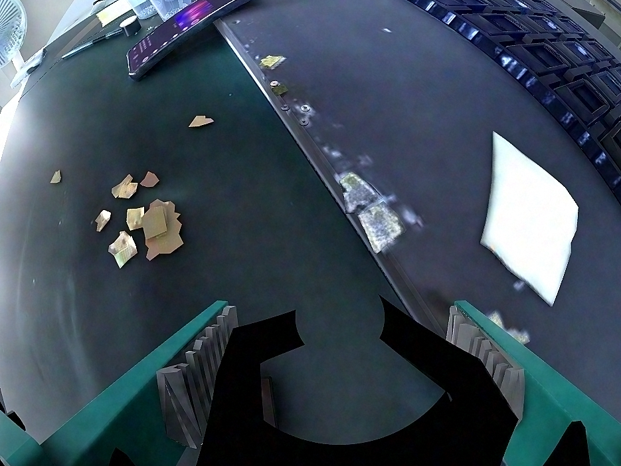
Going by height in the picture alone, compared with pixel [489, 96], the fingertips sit lower.
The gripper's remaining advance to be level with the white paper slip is 64 millimetres.
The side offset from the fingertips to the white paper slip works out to 105 millimetres right.
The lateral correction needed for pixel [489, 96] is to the right.
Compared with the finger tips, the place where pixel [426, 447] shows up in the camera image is lower.
